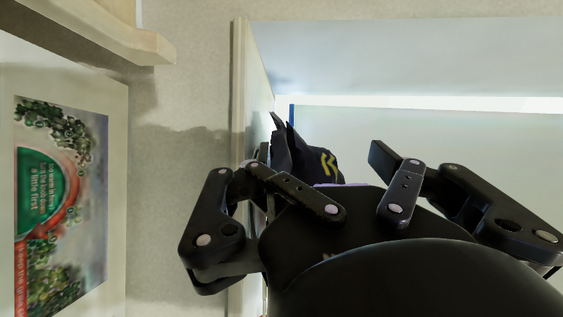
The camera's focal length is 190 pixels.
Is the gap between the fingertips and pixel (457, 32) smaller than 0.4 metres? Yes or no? yes
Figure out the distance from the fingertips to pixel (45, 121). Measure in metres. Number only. 0.251
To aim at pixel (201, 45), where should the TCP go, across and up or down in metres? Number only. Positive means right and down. [-0.142, -0.083]
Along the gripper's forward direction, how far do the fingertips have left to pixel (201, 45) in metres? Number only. 0.142
